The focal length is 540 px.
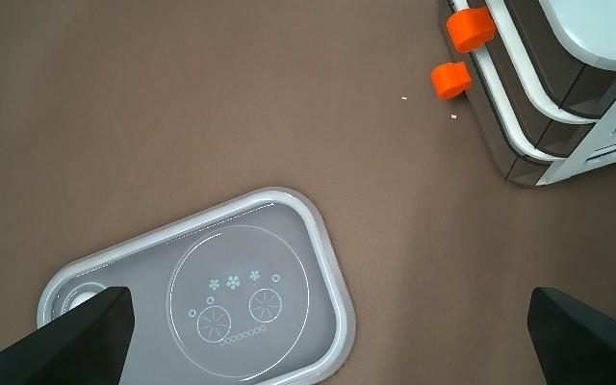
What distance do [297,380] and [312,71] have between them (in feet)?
0.624

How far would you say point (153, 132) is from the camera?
0.366m

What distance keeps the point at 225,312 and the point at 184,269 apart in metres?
0.038

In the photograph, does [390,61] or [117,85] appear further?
[117,85]

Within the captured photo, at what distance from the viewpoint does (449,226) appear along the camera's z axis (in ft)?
1.015

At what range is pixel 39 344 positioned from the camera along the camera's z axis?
90mm

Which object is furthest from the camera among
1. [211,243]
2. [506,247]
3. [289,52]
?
[289,52]

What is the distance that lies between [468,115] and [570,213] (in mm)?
79

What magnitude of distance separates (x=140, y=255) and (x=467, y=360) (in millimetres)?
206

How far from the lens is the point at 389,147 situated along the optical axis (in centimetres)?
32.8

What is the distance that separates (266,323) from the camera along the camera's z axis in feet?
1.039

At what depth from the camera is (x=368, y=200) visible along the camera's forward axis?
323 millimetres

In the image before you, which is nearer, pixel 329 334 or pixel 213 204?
pixel 329 334

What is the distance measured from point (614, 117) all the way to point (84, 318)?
20.2 centimetres

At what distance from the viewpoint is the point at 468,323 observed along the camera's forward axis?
0.967ft

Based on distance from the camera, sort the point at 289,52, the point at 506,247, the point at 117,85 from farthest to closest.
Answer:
the point at 117,85
the point at 289,52
the point at 506,247

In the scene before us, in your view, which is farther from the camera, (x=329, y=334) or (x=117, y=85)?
(x=117, y=85)

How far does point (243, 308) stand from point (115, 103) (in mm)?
172

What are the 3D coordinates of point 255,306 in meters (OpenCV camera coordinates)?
(-0.031, 0.068, 0.321)

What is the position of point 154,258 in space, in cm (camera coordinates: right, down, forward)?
(-9.7, 4.2, 34.2)

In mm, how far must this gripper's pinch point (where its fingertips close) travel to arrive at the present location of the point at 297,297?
202

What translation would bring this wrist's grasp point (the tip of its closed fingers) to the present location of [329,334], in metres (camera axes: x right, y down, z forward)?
(0.007, 0.056, 0.189)

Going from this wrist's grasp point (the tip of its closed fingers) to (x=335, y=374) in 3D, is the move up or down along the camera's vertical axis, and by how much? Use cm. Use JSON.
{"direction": "down", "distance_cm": 7.7}

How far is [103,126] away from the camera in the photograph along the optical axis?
375 millimetres

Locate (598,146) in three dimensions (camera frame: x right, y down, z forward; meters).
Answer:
(0.134, -0.021, 0.249)

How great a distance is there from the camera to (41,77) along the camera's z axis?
1.302 feet

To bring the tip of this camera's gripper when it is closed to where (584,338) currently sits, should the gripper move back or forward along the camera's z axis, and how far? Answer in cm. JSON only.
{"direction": "back", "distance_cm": 2.3}
